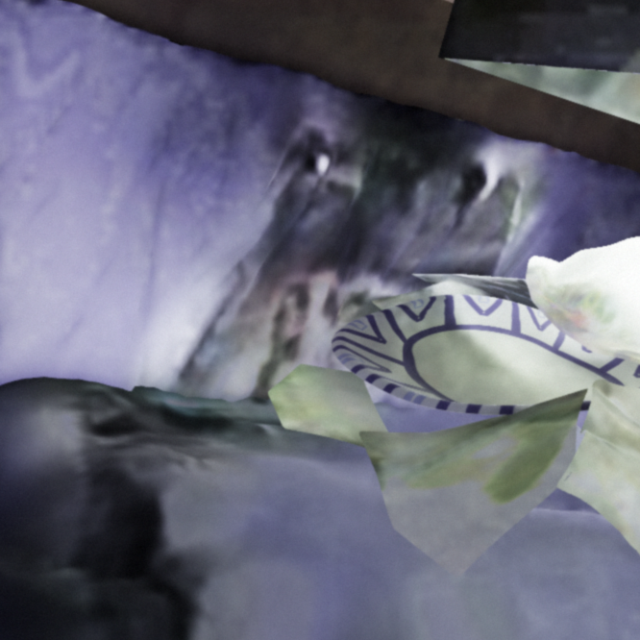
Depth reading at the point at (573, 527) (inches)? Round it. Write numbers in words.
thirteen inches
Let me know whether the point at (233, 15) is farther from the camera than 20 inches. (Y/N)
N
camera distance: the point at (521, 272) less than the point at (184, 323)? (Y/N)
N
Give an estimate of the distance between the point at (184, 323) and the point at (573, 527). (in inches) Round it. Write numbers in words.
nine inches
Compared with the point at (445, 165), is the point at (302, 460) closer to the camera? (Y/N)
Y
How much distance lies between the point at (184, 555) and the point at (445, 165), point to point (inches)? Round it. Write numbers in words.
eleven inches
Tell me the distance from the viewpoint to the point at (184, 555). (in inches) Round it. Write numbers in words.
ten inches
What's the spatial distance between the point at (521, 272) and the point at (302, 460) (inches)? Round it. Write numbers in words.
nine inches
